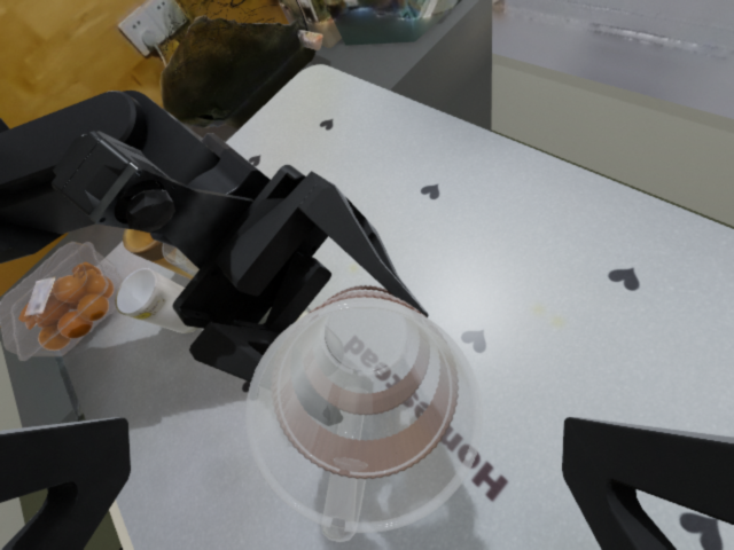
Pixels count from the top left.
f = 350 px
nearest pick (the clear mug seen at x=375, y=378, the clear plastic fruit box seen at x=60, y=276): the clear mug
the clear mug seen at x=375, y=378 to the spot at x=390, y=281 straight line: 3.2 inches
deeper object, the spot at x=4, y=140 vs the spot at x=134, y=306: the spot at x=134, y=306
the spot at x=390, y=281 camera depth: 6.5 inches
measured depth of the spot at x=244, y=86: 38.3 inches
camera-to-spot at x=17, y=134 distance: 9.5 inches
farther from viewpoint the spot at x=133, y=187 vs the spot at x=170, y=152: the spot at x=170, y=152
